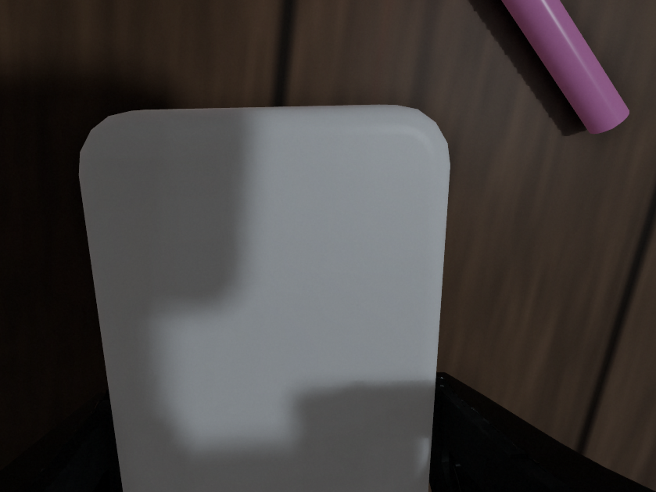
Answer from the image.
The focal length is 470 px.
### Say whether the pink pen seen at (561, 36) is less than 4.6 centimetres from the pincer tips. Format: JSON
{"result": false}

